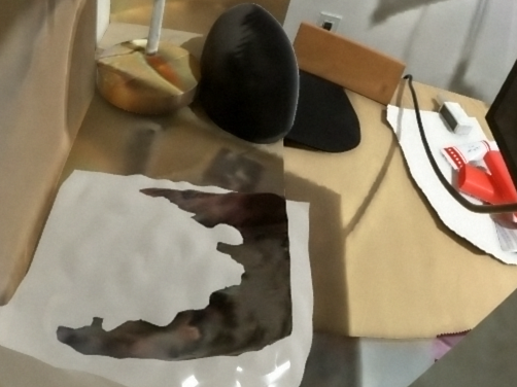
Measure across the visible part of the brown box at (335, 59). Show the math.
Actual span ≈ 15.7 cm
Endpoints: (293, 41), (397, 85)
Span in the image = √((397 − 293)² + (85 − 41)²) = 113 px
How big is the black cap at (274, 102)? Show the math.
Actual span ≈ 19.2 cm
Endpoints: (208, 32), (321, 151)
Span in the image = √((321 − 208)² + (151 − 32)²) = 164 px
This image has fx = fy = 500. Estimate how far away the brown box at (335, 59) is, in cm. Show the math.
Distance from the camera = focal length × actual span ÷ span in the image = 500 × 15.7 ÷ 113 = 69.5 cm
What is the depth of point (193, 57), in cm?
57.6
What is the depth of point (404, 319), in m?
0.45
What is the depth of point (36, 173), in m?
0.37
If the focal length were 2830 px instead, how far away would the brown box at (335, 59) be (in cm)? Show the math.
Distance from the camera = focal length × actual span ÷ span in the image = 2830 × 15.7 ÷ 113 = 393.2 cm
